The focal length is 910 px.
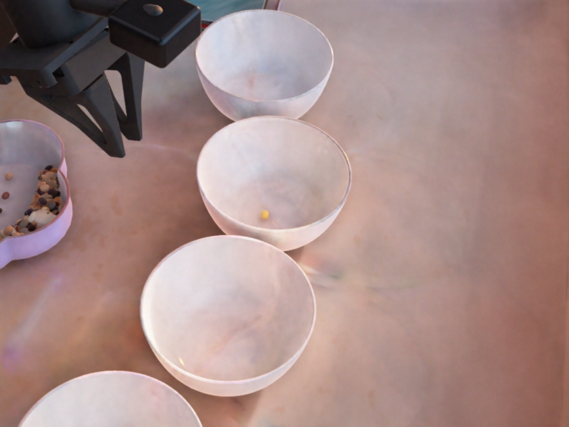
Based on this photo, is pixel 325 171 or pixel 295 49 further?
pixel 295 49

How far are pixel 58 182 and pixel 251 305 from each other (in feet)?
0.621

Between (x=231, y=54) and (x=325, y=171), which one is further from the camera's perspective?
(x=231, y=54)

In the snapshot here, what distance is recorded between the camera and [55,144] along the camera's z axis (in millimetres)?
727

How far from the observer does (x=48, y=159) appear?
0.746 metres

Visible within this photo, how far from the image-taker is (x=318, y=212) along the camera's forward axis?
0.728 meters

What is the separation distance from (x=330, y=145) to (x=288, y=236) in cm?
9.7

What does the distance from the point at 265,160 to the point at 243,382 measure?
229 millimetres

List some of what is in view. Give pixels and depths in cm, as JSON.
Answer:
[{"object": "small white bowl", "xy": [309, 183], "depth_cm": 74.3}]

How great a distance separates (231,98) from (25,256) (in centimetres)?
20.6

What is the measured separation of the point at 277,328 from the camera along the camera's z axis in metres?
0.658

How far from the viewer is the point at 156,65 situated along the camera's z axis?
1.769ft

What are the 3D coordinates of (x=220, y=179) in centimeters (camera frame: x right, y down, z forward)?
(-5.2, -2.7, 73.0)

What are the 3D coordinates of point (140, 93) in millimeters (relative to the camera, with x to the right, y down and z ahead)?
(-101, -84, 634)

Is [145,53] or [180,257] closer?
[145,53]

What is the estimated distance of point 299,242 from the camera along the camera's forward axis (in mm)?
676

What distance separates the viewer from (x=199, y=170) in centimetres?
68.7

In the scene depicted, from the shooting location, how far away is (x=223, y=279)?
26.34 inches
